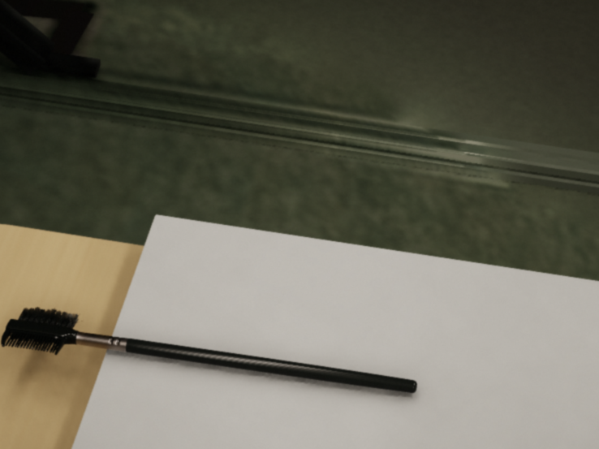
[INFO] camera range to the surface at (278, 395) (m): 0.461
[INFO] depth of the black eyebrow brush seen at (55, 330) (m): 0.471
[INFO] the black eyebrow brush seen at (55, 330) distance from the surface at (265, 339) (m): 0.082
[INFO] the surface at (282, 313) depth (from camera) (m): 0.487
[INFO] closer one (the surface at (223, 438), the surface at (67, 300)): surface at (223, 438)
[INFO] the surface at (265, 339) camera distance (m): 0.478
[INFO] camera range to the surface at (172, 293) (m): 0.493
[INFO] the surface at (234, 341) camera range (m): 0.478
